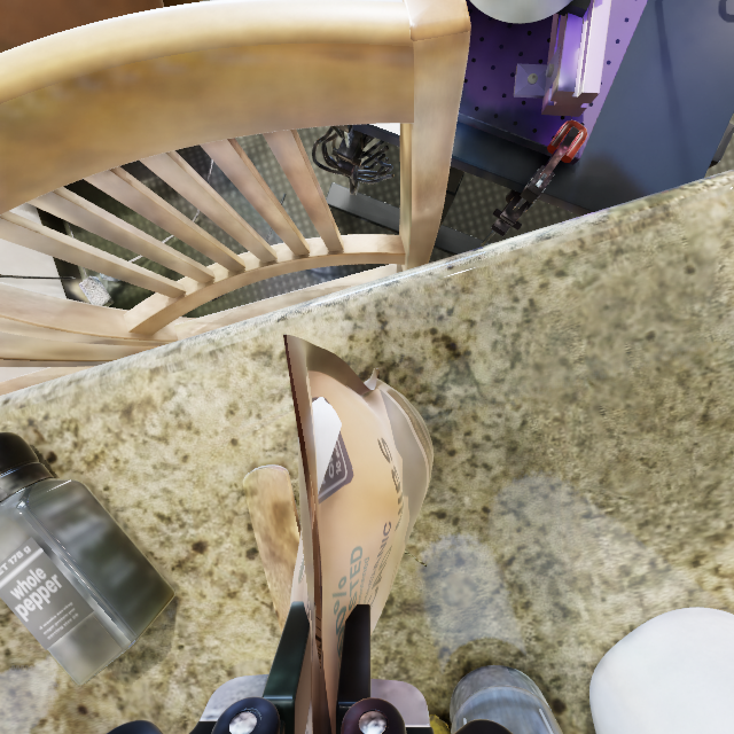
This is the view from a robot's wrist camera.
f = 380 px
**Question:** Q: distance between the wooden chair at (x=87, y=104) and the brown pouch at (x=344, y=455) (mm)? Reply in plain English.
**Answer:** Estimated: 263 millimetres.

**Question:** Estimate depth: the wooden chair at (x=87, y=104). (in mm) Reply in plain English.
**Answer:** Looks like 218 millimetres.

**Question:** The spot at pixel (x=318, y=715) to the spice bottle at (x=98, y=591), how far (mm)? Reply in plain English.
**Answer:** They're about 254 millimetres apart.

